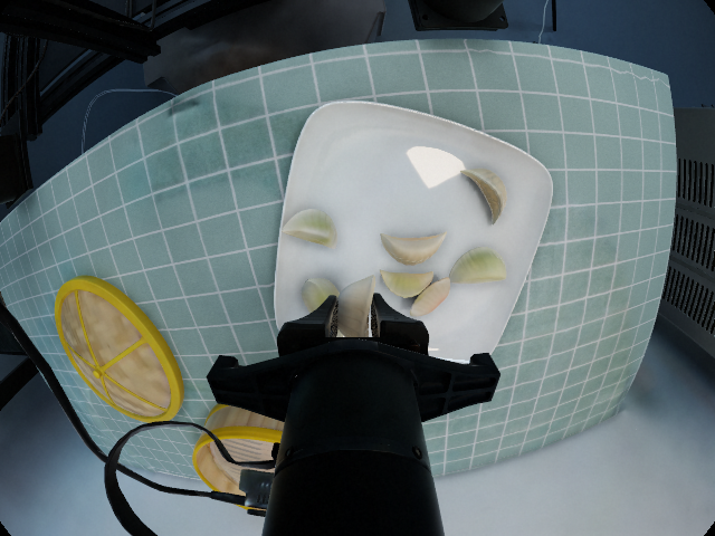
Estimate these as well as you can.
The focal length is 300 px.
### Of the beige dumpling seen at <426, 245> and the bamboo steamer lid seen at <112, 355>, which is a longer way from the camera?
the bamboo steamer lid

### Give me the range from the camera to the green dumpling seen at <474, 262>.
25.5 centimeters

### depth check: the spot at pixel <428, 104> vs the spot at pixel <340, 30>, which is farther
the spot at pixel <340, 30>

### For this image, is the camera closer to the spot at pixel <85, 97> or not, when compared with the pinkish dumpling seen at <438, 289>? Return a boolean.
false

### I need the actual distance from the beige dumpling seen at <426, 245> to the bamboo steamer lid seen at <112, 355>, not the on-screen one.
40.9 centimeters

### How far does the camera sit from the spot at pixel <470, 305>?
29.2 centimeters

